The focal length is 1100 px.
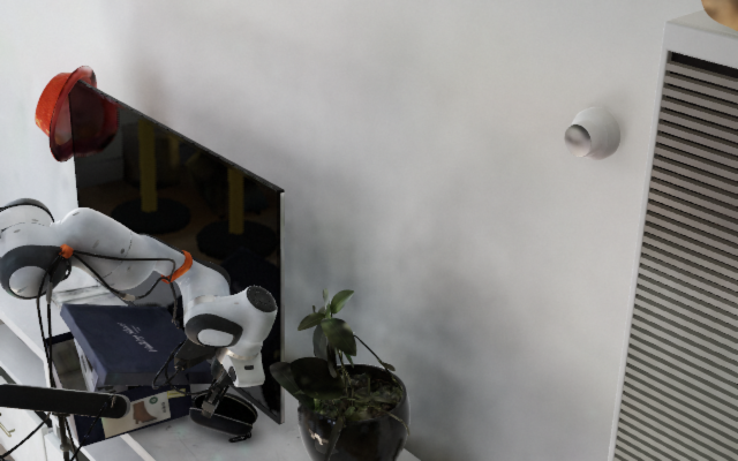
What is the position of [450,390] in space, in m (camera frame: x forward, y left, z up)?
(2.392, -0.177, -0.348)

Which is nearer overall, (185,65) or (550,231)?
(550,231)

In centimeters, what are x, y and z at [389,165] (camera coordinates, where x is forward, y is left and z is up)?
(232.2, -4.3, 13.8)

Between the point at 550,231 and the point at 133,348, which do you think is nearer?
the point at 550,231

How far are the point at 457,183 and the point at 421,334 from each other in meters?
0.400

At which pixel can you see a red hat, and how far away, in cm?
(54,104), 282.6 cm

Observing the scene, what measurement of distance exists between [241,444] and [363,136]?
0.748 metres

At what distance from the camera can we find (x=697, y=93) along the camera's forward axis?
1.532 metres

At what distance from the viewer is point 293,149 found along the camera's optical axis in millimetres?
2568

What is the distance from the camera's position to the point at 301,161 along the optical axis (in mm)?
2559

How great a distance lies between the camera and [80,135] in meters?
2.909

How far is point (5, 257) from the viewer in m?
1.883

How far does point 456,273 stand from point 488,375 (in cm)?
22.3

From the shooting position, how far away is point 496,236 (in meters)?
2.141

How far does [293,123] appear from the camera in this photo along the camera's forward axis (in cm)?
253.8

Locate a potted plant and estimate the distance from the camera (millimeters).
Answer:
[361, 406], 2255 millimeters

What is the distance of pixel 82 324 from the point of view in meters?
2.553

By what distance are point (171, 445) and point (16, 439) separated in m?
0.864

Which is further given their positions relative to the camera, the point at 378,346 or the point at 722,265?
the point at 378,346
